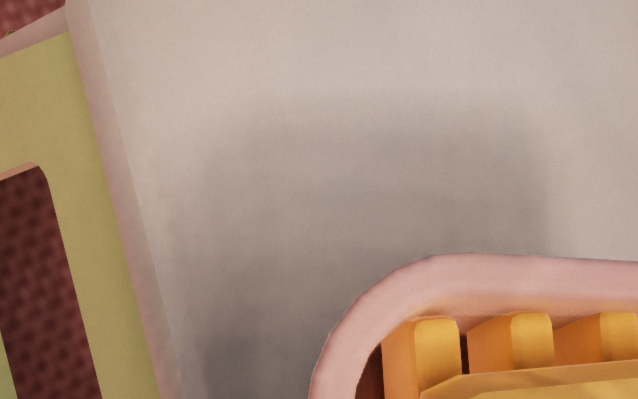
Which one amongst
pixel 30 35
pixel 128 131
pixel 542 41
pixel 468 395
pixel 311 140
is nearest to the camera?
pixel 468 395

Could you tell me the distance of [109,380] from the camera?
17.6 centimetres

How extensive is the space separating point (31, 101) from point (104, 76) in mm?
53

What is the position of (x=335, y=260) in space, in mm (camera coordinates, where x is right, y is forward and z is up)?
(4, 157, -13)

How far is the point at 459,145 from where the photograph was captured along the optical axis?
18.3 cm

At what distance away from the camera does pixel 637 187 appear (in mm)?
227

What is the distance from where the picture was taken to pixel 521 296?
87 mm

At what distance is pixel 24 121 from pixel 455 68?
0.367ft

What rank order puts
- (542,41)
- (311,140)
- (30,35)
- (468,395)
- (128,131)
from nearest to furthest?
(468,395), (128,131), (311,140), (30,35), (542,41)

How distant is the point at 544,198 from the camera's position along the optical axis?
0.200 metres

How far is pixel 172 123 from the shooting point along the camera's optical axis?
0.456 ft

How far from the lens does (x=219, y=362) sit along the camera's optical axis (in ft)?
0.455

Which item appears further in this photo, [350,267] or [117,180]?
[350,267]

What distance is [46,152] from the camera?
0.177m

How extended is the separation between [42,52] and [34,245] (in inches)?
6.80

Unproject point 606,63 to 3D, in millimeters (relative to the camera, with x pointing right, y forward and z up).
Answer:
(91, 225, 43)

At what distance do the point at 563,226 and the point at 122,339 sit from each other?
124 mm

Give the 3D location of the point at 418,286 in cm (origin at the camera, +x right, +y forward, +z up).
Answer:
(1.2, 8.3, -1.0)

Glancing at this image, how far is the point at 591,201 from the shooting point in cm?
21.2

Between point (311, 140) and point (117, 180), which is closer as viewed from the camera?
point (117, 180)

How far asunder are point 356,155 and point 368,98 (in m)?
0.015

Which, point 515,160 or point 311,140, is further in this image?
point 515,160
